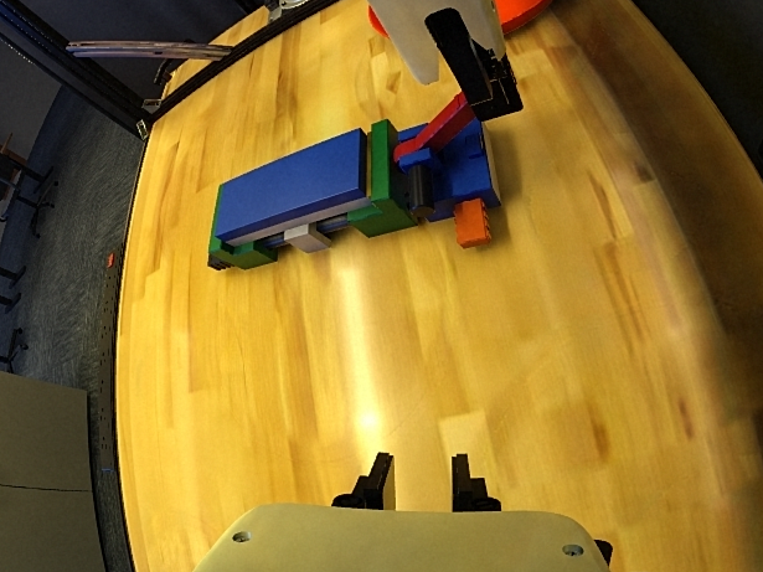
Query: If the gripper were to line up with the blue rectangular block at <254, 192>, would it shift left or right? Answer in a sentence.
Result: The side of the gripper that the blue rectangular block at <254, 192> is on is the left.
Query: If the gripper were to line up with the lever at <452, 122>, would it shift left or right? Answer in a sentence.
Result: The side of the gripper that the lever at <452, 122> is on is the right.
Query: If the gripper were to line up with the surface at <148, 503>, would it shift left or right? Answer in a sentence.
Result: The side of the gripper that the surface at <148, 503> is on is the left.
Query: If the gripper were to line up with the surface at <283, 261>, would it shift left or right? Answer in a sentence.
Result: The side of the gripper that the surface at <283, 261> is on is the left.
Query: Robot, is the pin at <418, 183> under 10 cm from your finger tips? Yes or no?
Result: No.
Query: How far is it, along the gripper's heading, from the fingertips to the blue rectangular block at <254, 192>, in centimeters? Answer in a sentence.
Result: Projected onto the approach axis, the distance from the fingertips to the blue rectangular block at <254, 192> comes to 16.0 cm.
